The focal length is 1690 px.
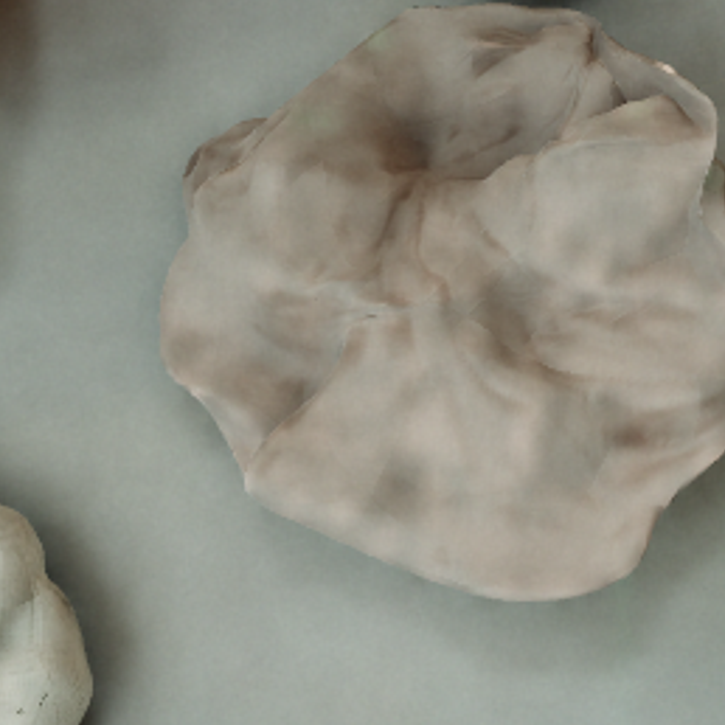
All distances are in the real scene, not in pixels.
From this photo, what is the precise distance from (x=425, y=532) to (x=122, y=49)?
0.679 feet

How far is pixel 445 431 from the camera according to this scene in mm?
476

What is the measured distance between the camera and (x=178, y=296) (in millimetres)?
512

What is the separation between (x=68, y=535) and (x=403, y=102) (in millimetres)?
169

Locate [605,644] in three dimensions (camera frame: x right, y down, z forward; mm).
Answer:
(74, 86, 514)

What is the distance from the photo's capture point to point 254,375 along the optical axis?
50.9 centimetres

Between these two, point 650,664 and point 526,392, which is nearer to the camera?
point 526,392

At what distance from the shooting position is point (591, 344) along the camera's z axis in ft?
1.577

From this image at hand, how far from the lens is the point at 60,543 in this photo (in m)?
0.524

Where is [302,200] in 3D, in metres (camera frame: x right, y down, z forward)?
(-0.018, -0.047, 0.494)

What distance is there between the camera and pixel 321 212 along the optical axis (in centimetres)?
49.4

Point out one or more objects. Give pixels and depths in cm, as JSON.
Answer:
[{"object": "light pink cloth", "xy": [431, 200], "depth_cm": 50.9}]

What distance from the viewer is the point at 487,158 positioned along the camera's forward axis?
52.9 centimetres

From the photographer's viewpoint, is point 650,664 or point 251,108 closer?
point 650,664

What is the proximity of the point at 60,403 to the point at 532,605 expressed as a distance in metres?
0.161

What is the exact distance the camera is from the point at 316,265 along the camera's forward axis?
48.9cm

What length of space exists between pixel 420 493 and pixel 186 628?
9.0cm

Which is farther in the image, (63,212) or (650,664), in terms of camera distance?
(63,212)
